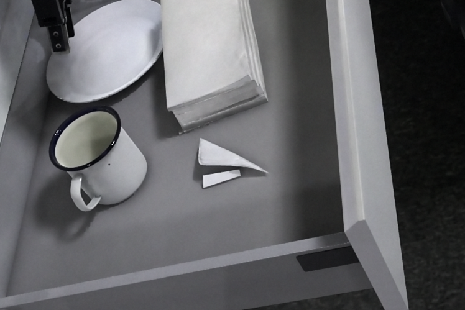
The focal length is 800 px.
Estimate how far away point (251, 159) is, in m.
0.89
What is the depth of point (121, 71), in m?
1.07
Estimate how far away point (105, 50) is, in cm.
111.5
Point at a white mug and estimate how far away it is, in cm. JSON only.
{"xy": [101, 149], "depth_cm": 97.1}
